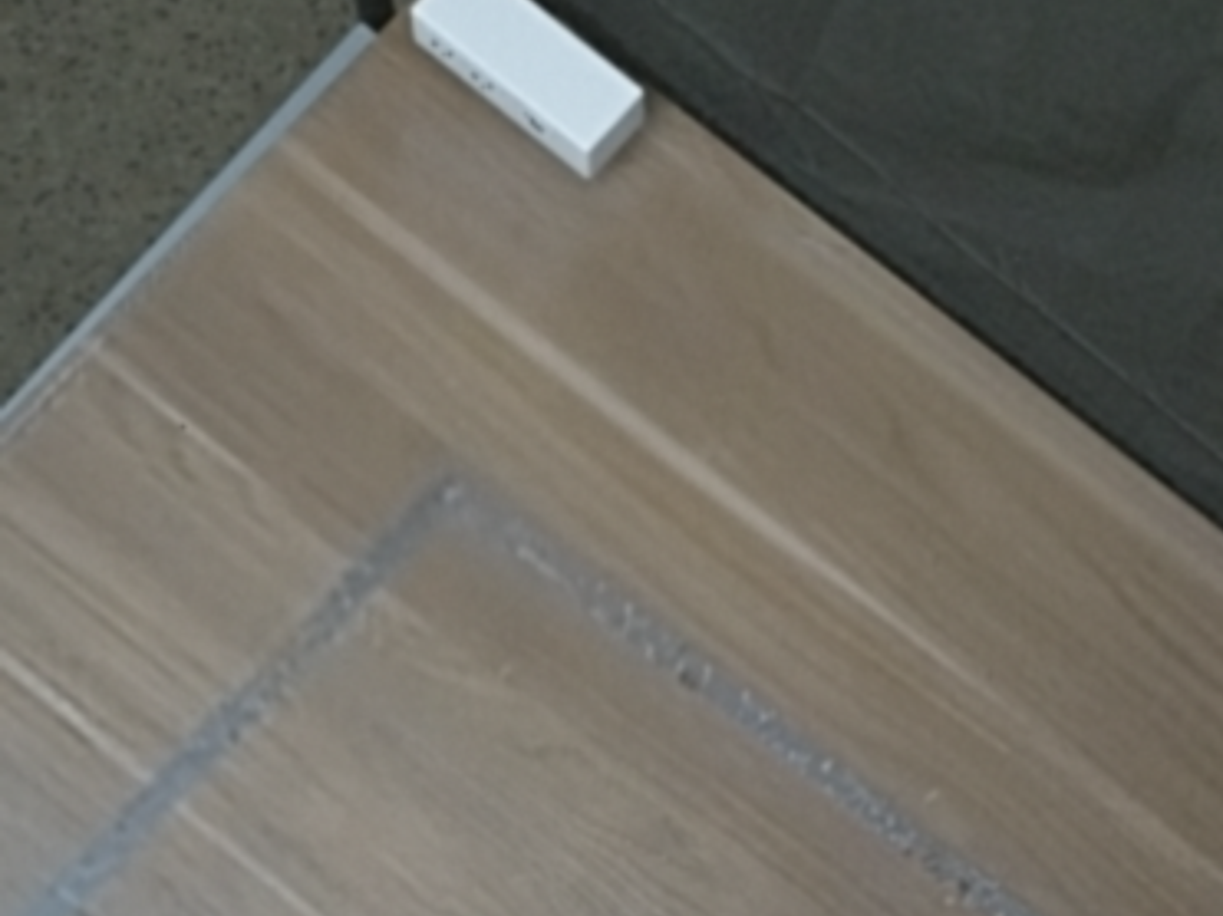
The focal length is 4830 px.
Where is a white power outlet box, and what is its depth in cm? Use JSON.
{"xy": [604, 100], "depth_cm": 275.8}
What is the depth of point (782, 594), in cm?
270.3
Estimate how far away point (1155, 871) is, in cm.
265.2
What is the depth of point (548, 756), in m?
2.664
